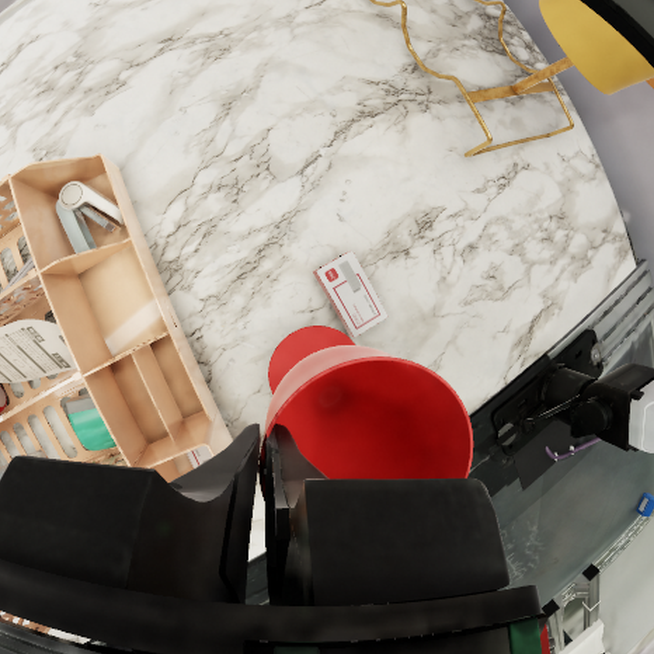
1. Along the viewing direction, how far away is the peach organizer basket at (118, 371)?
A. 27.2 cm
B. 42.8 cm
A
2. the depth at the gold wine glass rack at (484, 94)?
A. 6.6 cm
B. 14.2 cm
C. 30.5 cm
C
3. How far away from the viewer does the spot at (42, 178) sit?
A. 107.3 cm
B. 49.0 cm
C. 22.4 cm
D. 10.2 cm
C
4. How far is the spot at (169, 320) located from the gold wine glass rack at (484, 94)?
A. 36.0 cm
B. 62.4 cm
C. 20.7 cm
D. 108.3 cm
A
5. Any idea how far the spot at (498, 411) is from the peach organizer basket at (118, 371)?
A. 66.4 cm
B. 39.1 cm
B
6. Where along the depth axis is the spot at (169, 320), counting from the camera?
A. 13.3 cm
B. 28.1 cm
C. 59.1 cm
B
